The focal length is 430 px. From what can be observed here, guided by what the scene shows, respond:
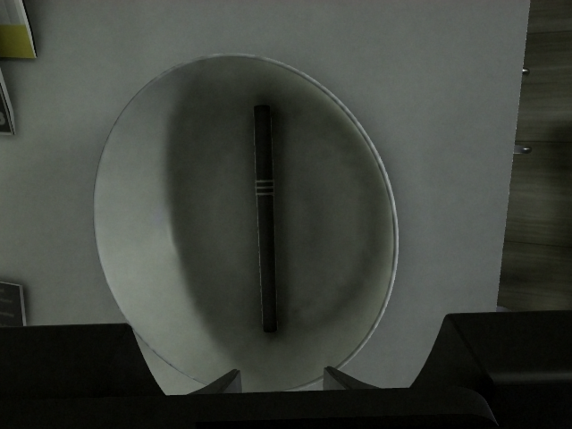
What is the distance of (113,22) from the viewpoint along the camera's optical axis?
30.1cm

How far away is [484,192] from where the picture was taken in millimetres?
227

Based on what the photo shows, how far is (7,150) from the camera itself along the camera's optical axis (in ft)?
1.177

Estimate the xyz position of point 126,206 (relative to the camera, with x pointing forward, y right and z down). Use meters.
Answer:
(0.259, -0.098, -0.005)

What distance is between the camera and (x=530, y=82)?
94.6 centimetres

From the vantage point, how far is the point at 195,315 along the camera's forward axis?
0.269 m

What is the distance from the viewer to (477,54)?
21.9 centimetres

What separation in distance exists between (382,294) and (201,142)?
0.149 m

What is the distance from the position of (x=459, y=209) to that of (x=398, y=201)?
0.107 feet

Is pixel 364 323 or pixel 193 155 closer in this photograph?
pixel 364 323

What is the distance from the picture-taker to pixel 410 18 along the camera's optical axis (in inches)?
9.00

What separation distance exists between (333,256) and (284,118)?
3.45 inches

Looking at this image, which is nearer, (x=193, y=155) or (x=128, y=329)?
(x=128, y=329)

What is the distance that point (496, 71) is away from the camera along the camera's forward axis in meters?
0.217

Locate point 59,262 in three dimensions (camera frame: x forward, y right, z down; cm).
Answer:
(35.3, -18.9, 4.0)

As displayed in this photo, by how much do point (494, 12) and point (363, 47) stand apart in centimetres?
6.6

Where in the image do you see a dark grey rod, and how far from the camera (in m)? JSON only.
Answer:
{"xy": [269, 296], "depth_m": 0.253}

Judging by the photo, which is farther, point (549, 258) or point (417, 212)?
point (549, 258)
